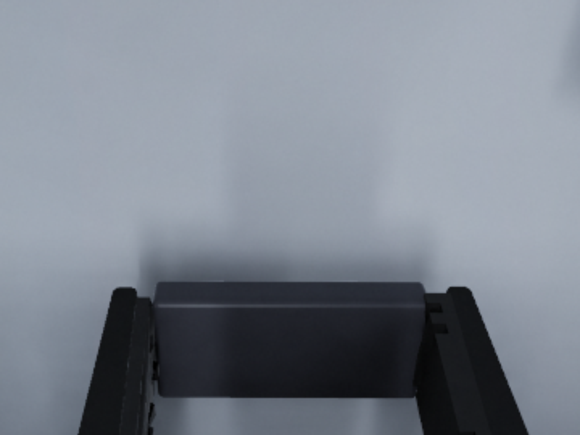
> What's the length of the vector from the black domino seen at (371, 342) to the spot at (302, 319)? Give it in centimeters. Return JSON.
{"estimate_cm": 1.2}
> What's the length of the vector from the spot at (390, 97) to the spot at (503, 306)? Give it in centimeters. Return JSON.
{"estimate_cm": 5.2}
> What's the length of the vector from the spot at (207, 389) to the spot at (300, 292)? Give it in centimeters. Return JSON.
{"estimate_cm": 2.3}
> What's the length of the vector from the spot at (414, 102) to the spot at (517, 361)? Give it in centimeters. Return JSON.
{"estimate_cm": 6.5}
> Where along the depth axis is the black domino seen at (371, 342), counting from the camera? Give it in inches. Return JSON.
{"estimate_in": 4.5}
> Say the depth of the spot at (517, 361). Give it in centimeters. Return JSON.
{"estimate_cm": 16.0}
